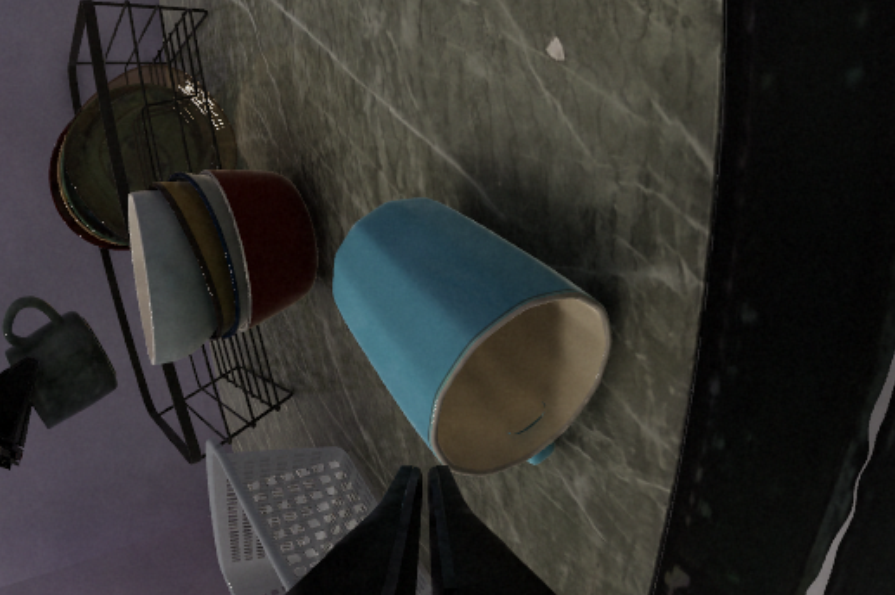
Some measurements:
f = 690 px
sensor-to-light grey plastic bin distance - 0.48 m
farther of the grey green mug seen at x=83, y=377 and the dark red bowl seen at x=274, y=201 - the grey green mug
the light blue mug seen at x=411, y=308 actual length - 0.12 m
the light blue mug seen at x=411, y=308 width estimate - 0.07 m
